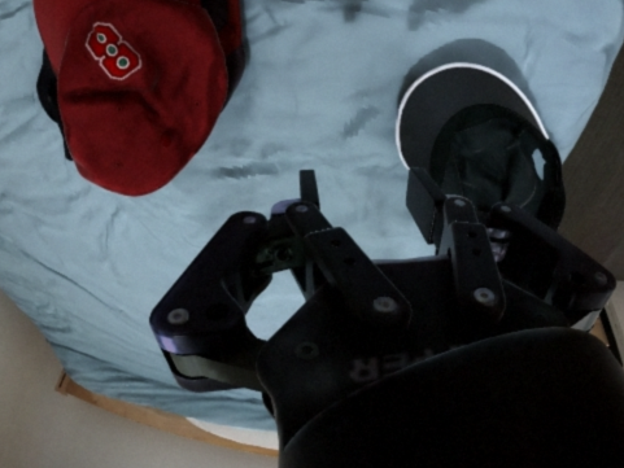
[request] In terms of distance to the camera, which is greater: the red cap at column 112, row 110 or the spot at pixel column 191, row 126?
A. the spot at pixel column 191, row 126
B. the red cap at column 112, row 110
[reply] A. the spot at pixel column 191, row 126
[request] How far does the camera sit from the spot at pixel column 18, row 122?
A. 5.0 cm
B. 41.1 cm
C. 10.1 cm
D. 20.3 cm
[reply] B. 41.1 cm
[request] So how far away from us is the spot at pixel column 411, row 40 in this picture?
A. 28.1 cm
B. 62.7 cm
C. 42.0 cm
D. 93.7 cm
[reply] A. 28.1 cm
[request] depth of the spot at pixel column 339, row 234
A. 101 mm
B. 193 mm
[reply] A. 101 mm
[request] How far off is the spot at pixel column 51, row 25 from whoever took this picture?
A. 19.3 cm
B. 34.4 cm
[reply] A. 19.3 cm
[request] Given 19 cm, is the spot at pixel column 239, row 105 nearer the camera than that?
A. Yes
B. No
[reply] B. No
